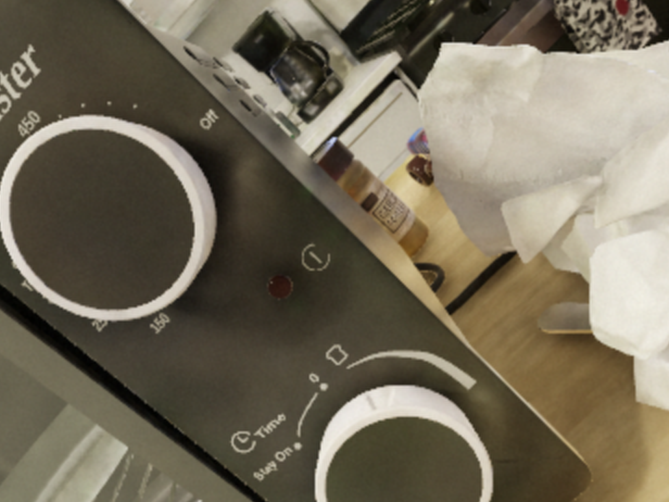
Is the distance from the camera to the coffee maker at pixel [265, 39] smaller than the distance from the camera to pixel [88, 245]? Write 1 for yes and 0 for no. 0
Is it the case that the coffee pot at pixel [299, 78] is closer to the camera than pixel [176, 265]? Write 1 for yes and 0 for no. 0
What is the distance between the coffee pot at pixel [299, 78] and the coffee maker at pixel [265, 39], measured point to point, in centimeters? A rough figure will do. 14 centimeters
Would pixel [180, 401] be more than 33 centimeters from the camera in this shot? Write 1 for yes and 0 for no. 0
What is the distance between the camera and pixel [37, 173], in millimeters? 108 millimeters
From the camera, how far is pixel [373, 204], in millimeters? 386 millimeters
